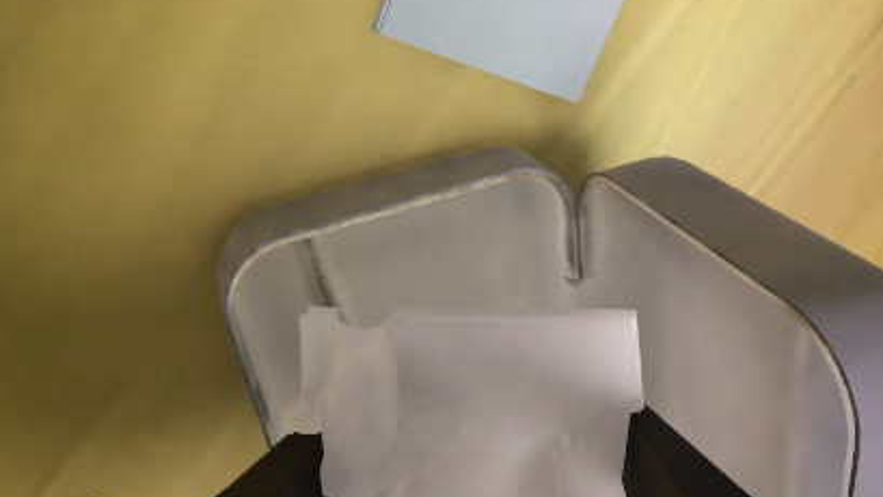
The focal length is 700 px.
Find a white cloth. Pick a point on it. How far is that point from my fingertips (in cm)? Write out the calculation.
Where the fingertips would meet: at (484, 428), depth: about 11.2 cm
White cloth: at (506, 454), depth: about 10.7 cm
Ahead = object depth - fingertip depth = 10.7 - 11.2 = -0.5 cm
Right of the fingertips: about 0.3 cm
Down from the fingertips: about 0.2 cm
Total distance = sqrt(ahead^2 + right^2 + down^2) = sqrt((-0.5)^2 + 0.3^2 + 0.2^2) = 0.6 cm
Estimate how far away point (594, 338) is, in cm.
9.6
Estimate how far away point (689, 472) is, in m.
0.082
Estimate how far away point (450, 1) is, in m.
0.117
